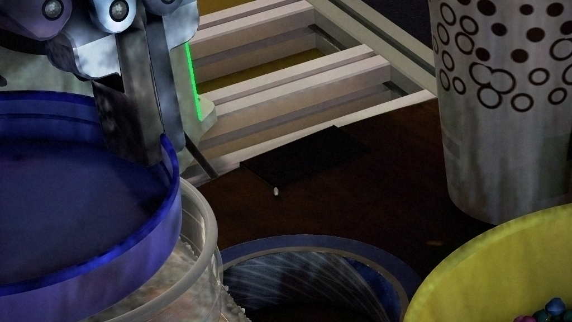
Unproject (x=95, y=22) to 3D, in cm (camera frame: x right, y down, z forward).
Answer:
(-4.7, -3.4, 41.6)

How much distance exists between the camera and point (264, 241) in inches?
25.70

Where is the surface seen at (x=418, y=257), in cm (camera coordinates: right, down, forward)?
(5.3, 3.9, 68.3)

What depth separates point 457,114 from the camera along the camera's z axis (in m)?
0.680

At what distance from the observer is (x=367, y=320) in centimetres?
64.8

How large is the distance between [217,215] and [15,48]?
0.378 metres

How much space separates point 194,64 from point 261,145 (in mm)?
179

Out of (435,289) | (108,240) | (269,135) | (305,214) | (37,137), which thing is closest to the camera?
(108,240)

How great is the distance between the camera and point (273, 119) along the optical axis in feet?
4.069

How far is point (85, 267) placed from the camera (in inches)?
15.27

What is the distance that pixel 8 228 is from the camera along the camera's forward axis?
429mm

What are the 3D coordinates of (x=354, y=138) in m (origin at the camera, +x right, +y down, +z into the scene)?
(0.031, -0.010, 0.764)

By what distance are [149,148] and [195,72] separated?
88.2 cm

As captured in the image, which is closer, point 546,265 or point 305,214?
point 546,265

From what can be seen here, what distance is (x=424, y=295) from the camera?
0.546 m

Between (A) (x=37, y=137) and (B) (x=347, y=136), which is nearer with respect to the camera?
(A) (x=37, y=137)

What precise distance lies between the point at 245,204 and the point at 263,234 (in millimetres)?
25

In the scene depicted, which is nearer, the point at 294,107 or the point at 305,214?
the point at 305,214

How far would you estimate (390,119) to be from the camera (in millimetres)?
779

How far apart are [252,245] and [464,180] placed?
0.100 meters

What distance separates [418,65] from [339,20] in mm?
82

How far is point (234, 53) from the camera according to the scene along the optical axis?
1336 mm

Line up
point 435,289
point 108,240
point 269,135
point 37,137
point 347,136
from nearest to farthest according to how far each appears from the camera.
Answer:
1. point 108,240
2. point 37,137
3. point 435,289
4. point 347,136
5. point 269,135
